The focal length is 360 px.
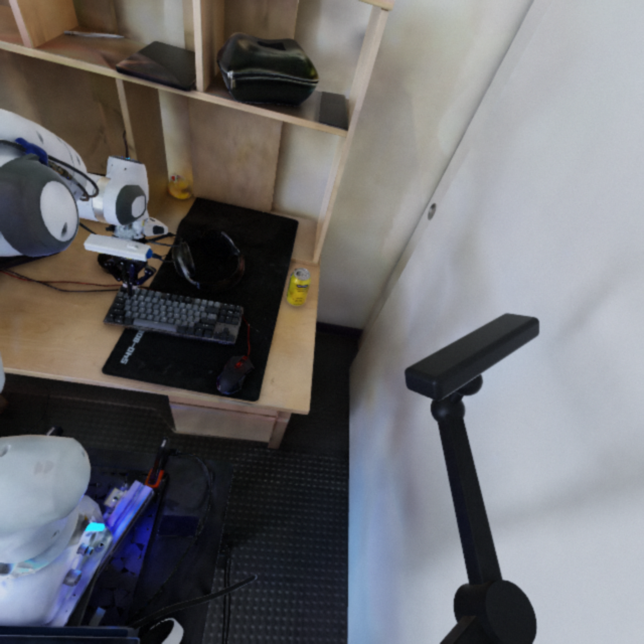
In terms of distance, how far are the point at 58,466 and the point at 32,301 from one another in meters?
0.793

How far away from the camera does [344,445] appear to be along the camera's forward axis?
1.724 meters

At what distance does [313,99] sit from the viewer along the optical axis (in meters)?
1.039

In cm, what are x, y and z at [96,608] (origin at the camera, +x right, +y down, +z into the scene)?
(-41.6, 52.7, 66.0)

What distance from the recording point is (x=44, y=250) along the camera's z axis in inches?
16.38

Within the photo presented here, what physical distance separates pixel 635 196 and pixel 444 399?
420 mm

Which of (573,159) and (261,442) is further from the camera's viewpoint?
(261,442)

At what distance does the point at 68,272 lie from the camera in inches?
42.31

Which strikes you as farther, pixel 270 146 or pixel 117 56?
pixel 270 146

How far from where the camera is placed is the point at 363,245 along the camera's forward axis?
62.92 inches

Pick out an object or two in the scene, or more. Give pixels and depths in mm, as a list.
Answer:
- flat black tablet (158, 70): 893 mm
- small yellow toy (173, 187): 1334 mm
- headphones (212, 239): 1159 mm
- wooden drawer (206, 423): 1451 mm
- black zipped case (287, 74): 880 mm

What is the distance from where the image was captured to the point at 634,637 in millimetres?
410

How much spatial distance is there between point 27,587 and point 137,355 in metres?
0.515

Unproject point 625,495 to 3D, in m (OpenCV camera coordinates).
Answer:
(0.378, 0.216, 0.447)

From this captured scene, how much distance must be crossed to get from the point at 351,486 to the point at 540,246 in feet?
4.146

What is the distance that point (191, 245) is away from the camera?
4.090 ft

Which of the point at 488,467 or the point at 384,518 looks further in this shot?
the point at 384,518

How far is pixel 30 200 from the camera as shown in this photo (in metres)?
0.382
